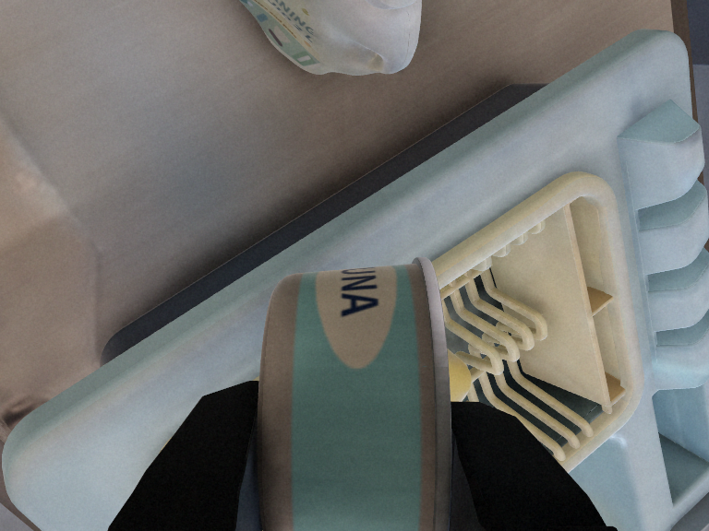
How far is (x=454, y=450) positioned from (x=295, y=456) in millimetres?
28

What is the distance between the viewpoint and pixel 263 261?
0.739 ft

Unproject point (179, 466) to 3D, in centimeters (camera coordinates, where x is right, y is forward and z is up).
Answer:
(-2.7, 9.0, -3.1)

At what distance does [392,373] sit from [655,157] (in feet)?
0.53

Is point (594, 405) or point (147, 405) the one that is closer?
point (147, 405)

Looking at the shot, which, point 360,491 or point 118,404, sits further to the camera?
point 118,404

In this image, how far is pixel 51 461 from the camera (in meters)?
0.15

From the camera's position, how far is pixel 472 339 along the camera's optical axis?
238mm

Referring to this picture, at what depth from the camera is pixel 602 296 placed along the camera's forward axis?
0.24 metres

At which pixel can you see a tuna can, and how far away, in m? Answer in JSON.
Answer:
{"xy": [355, 470], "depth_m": 0.097}

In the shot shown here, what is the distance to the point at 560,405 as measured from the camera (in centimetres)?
26.6

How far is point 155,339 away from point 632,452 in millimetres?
242

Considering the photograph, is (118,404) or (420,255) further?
(420,255)

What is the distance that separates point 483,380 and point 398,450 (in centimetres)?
18.3

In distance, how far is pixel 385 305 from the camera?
4.24 inches

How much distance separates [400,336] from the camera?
103 millimetres

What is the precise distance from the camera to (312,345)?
0.10m

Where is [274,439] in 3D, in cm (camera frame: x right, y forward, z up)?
(-1.3, 9.8, -2.9)

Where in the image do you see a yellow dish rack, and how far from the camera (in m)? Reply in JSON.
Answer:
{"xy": [546, 289], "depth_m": 0.237}
